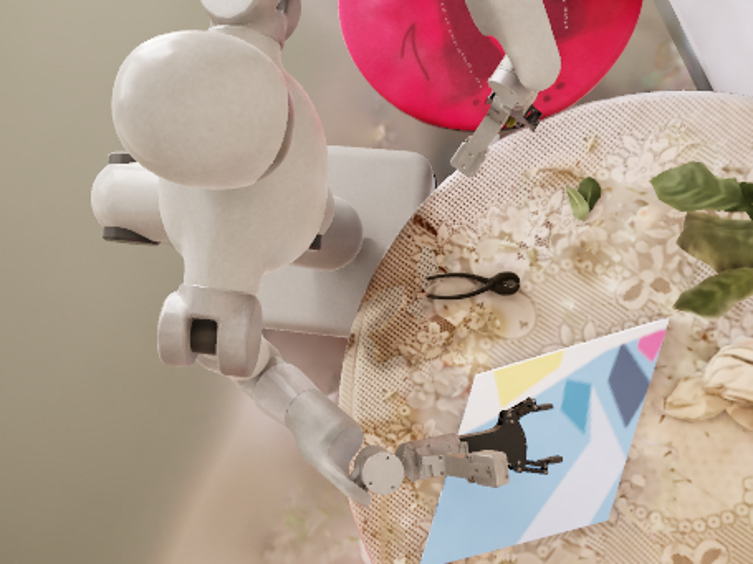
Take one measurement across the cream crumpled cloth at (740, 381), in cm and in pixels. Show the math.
Actual size ~ 12.1 cm
Endpoints: (734, 418), (747, 347)
Size in pixels = sqrt((747 - 734)**2 + (418 - 347)**2) = 72 px
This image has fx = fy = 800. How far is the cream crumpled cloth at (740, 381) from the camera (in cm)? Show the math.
Distance = focal length * actual size / size in pixels = 800 * 12.1 / 72 = 134.4 cm
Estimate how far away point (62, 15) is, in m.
2.411
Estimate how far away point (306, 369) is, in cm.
229.3
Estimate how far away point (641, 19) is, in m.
2.144
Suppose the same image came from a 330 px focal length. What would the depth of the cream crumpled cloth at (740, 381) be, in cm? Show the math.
Distance = focal length * actual size / size in pixels = 330 * 12.1 / 72 = 55.5 cm
